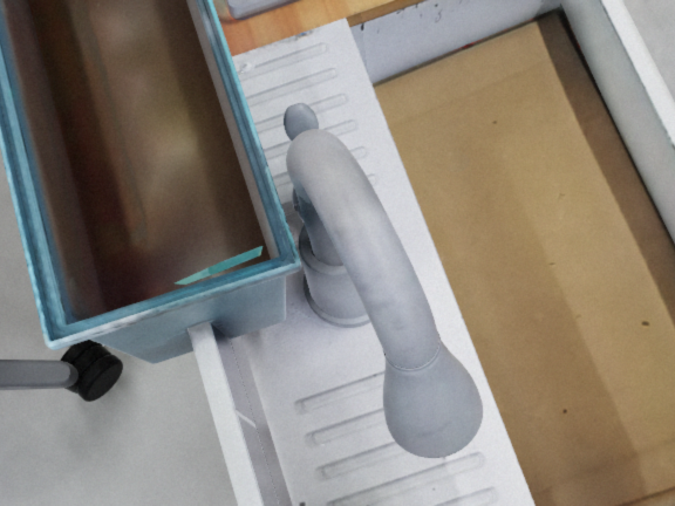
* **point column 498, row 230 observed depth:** 61.0cm
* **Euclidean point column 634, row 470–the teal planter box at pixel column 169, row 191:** 32.3cm
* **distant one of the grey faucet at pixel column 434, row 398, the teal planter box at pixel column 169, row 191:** the teal planter box
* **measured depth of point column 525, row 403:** 58.3cm
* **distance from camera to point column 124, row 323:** 34.0cm
